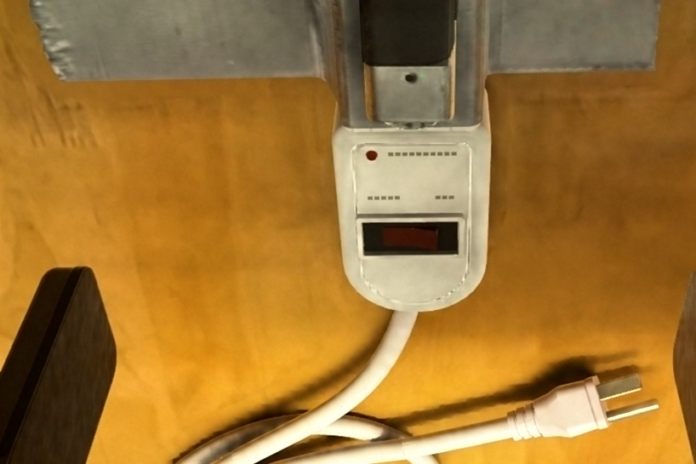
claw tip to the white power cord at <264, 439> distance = 26 cm
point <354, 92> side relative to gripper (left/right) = Left
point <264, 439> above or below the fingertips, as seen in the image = Below
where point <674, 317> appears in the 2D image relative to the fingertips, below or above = Below
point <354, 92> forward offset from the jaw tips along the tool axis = 12 cm
